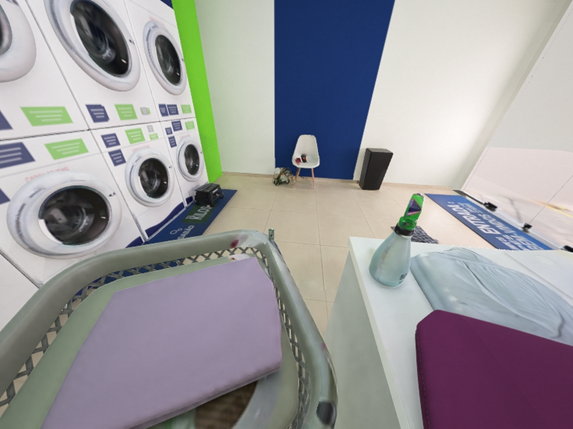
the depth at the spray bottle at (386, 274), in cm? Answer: 41.8
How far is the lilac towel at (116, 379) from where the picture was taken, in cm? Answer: 30.8
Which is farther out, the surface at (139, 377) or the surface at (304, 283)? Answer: surface at (304, 283)
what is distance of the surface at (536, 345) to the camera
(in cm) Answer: 26.1
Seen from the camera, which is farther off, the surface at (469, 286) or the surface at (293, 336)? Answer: surface at (293, 336)
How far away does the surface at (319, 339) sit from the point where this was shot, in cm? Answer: 38.1
